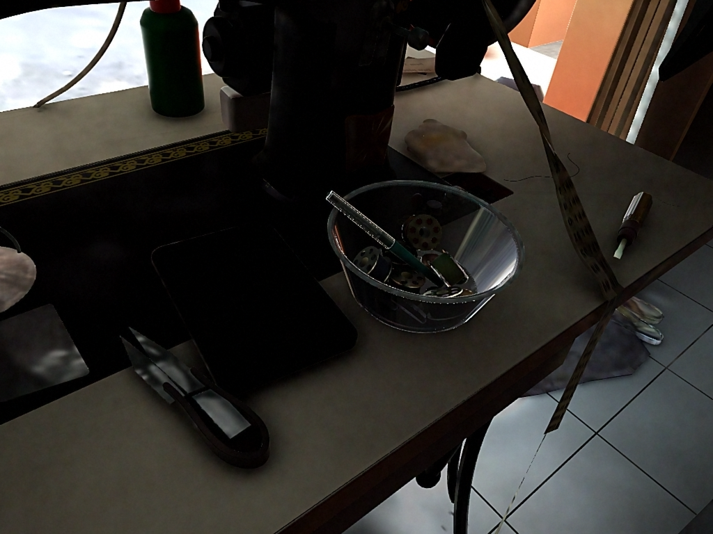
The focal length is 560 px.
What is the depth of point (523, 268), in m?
0.329
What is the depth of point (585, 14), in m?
1.272
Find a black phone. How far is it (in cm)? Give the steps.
Position in the image: (207, 277)
Edges: (188, 332), (308, 270)
Apparent size = √((308 − 188)² + (332 − 270)²) = 135 px
Physical size ≈ 7.1 cm
Distance = focal length × physical size / apparent size = 560 × 7.1 / 135 = 29.5 cm
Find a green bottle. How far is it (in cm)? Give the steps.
Position in the image: (175, 30)
Edges: (168, 13), (176, 117)
Apparent size = √((176 − 168)² + (117 − 13)²) = 104 px
Physical size ≈ 7.5 cm
Distance = focal length × physical size / apparent size = 560 × 7.5 / 104 = 40.4 cm
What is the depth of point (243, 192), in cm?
36.2
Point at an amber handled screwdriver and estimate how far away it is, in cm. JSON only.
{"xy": [633, 224], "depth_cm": 35.4}
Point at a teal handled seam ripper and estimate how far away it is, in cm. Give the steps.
Position in the image: (425, 270)
Edges: (392, 245), (444, 284)
Apparent size = √((444 − 392)² + (284 − 245)²) = 65 px
Physical size ≈ 3.6 cm
Distance = focal length × physical size / apparent size = 560 × 3.6 / 65 = 31.0 cm
